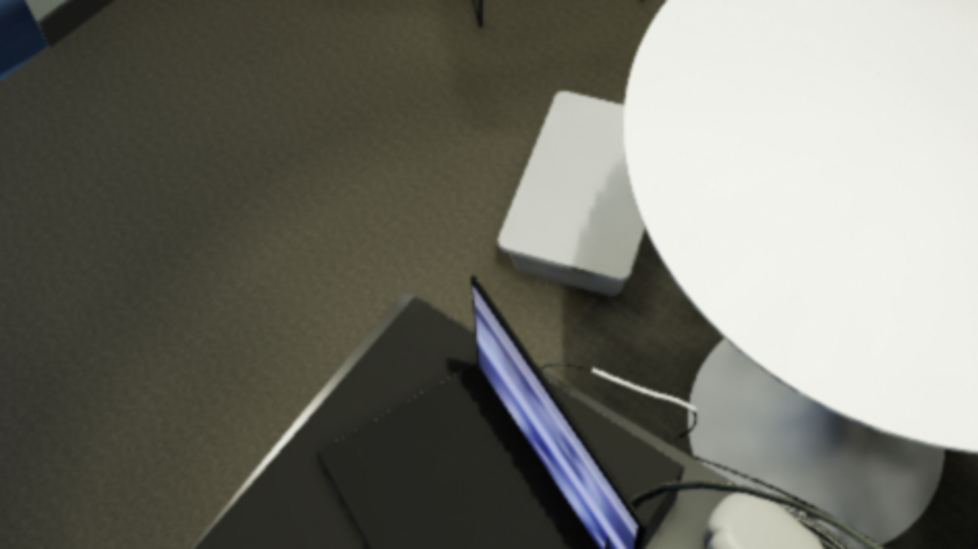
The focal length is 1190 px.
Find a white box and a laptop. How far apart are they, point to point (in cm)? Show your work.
White box: at (581, 195), depth ≈ 267.7 cm
Laptop: at (512, 504), depth ≈ 146.6 cm
Gap in the image plane ≈ 34.2 cm
Depth gap = 267.7 - 146.6 = 121.1 cm
Straight-line distance = √(gap in the image plane² + depth gap²) = √(34.2² + 121.1²) = 125.8 cm
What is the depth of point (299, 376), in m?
2.566
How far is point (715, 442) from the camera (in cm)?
248.2
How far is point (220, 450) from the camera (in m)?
2.464
